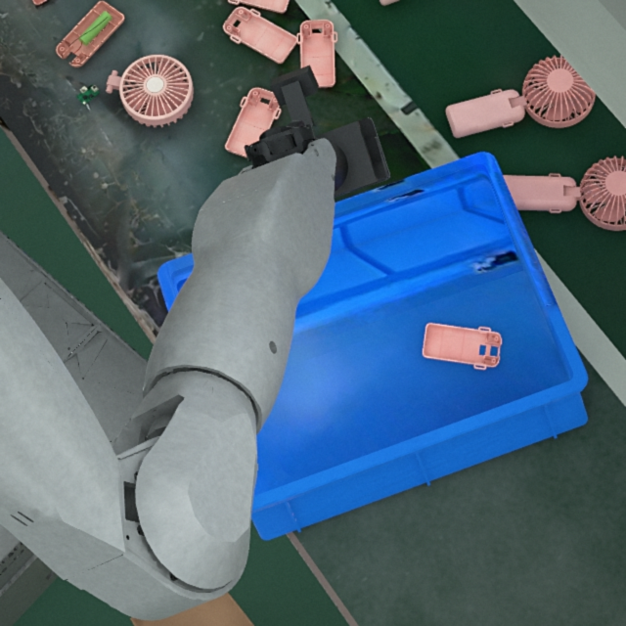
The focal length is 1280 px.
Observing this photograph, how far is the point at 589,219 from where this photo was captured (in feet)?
5.11

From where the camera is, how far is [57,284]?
81.30 inches

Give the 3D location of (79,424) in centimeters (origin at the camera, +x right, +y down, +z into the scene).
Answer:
(-14.8, 7.1, 81.4)

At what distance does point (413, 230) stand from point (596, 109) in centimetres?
28.9

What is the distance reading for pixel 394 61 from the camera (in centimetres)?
163.7

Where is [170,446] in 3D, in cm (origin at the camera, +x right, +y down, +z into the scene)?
(-9.7, 9.1, 87.9)

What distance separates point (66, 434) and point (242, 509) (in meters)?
0.14

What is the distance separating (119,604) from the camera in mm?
869

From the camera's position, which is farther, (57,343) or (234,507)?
(57,343)

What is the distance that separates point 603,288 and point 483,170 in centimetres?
20.7

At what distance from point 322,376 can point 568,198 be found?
370 millimetres

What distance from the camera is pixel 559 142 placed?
1.60 meters

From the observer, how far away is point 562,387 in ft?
4.56

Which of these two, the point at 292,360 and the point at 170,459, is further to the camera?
the point at 292,360

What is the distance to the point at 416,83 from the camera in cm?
162.6

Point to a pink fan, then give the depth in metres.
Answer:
(532, 197), 1.551 metres

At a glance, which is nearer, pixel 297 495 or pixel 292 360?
pixel 297 495

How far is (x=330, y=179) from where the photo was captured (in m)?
1.18

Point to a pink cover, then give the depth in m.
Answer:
(447, 337), 1.502 m
